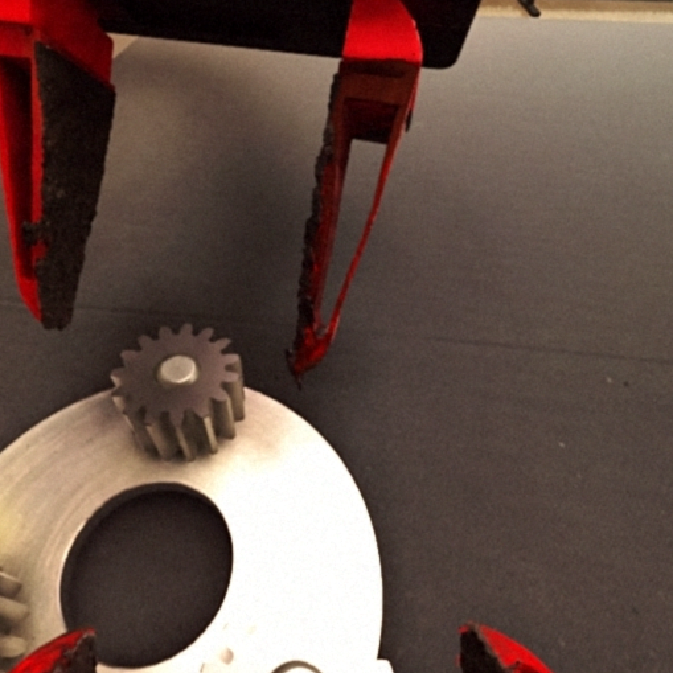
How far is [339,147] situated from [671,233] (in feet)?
0.88

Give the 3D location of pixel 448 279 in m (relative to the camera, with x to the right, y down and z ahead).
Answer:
(0.055, -0.028, 0.228)

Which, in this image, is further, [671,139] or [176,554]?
[671,139]

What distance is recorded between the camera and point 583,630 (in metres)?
0.13

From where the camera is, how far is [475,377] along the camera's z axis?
0.19 metres

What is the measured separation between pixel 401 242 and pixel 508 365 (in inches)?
3.65

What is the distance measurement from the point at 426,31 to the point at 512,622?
0.508 ft

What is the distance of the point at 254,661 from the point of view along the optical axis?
0.08m

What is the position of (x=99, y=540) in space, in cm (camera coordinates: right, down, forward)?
(-7.7, 6.7, 12.2)

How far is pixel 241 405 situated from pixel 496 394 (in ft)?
0.35

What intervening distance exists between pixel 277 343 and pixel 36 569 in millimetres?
119

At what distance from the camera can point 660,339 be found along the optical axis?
0.21m

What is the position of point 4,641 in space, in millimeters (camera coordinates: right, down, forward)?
(-81, 75, 86)

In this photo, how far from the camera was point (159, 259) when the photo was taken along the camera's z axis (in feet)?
0.71

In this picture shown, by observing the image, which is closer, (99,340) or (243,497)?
(243,497)

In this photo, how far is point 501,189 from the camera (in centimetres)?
29.5

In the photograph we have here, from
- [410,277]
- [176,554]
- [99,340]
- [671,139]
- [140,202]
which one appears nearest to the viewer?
[176,554]

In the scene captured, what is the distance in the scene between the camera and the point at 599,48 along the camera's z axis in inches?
20.14

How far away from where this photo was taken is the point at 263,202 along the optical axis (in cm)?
26.3

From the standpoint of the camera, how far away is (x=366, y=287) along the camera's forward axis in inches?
8.59

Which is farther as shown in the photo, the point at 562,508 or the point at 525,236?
the point at 525,236

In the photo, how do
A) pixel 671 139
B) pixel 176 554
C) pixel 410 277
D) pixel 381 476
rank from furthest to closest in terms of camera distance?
pixel 671 139
pixel 410 277
pixel 381 476
pixel 176 554

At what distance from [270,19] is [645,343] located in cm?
20.4
